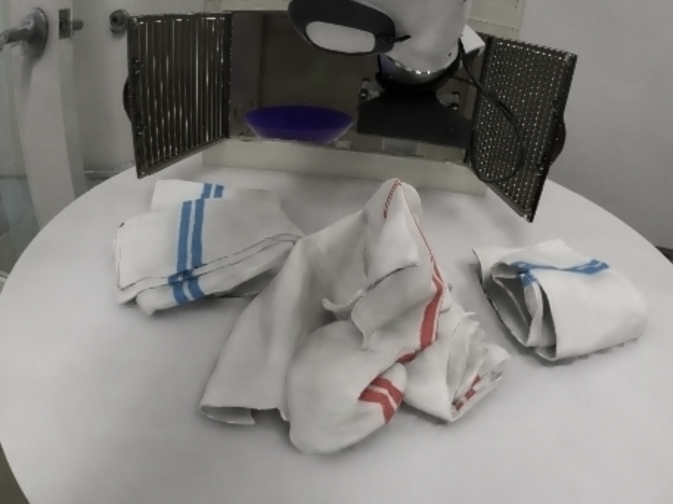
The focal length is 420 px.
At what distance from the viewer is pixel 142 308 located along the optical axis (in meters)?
0.335

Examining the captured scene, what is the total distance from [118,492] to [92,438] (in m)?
0.048

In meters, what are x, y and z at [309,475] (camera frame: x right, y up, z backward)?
(-0.019, -0.133, -0.226)

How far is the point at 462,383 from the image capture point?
10.01 inches

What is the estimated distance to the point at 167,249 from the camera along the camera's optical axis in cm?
38.4

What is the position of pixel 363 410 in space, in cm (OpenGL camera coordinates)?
(1.5, -9.2, -23.1)

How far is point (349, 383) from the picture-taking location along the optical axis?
236 mm

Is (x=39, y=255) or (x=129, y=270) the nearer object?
(x=129, y=270)

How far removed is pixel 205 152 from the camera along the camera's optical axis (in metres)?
0.649

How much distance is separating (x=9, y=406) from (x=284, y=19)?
819 millimetres

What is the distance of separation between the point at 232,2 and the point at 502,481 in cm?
64.6

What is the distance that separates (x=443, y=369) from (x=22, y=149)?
94.5cm

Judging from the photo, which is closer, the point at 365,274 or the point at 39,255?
the point at 365,274

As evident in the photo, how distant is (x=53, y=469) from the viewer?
0.202 m

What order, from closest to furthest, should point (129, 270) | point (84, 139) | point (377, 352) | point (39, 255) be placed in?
point (377, 352) → point (129, 270) → point (39, 255) → point (84, 139)

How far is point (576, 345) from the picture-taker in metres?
0.298

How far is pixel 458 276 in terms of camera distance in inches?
16.73
